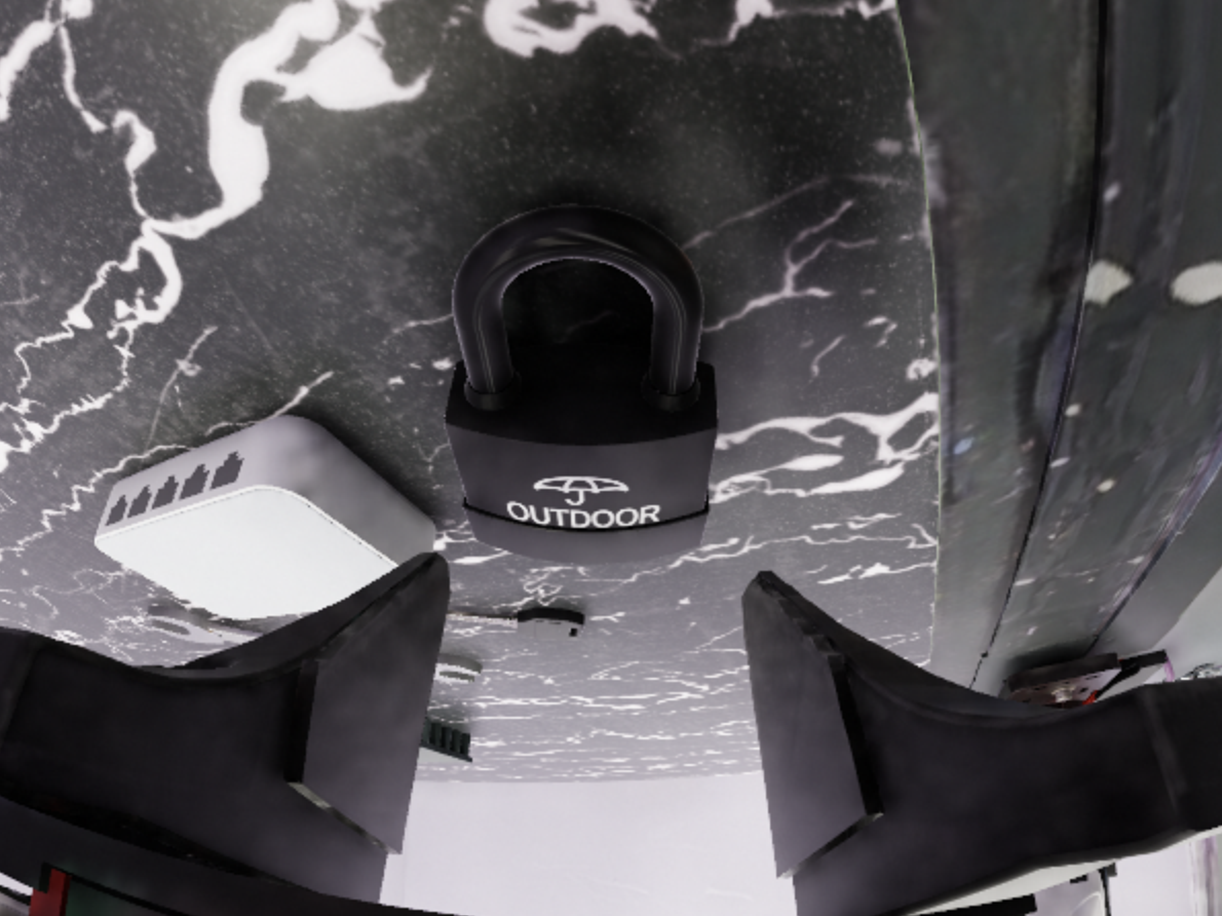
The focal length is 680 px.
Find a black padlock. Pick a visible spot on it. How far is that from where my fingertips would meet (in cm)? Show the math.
Where the fingertips would meet: pixel (594, 555), depth ≈ 14.5 cm
Black padlock: pixel (594, 454), depth ≈ 12.5 cm
Forward = object depth - fingertip depth = 12.5 - 14.5 = -2.0 cm
Right of the fingertips ≈ 0.1 cm
Down from the fingertips ≈ -1.9 cm
Total distance = √(forward² + right² + down²) = √((-2.0)² + 0.1² + (-1.9)²) = 2.8 cm
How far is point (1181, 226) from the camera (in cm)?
9.8
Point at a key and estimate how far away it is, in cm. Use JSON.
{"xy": [563, 629], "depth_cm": 27.2}
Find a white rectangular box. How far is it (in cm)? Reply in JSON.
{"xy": [228, 541], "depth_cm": 16.8}
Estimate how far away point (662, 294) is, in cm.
10.2
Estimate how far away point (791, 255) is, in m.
0.115
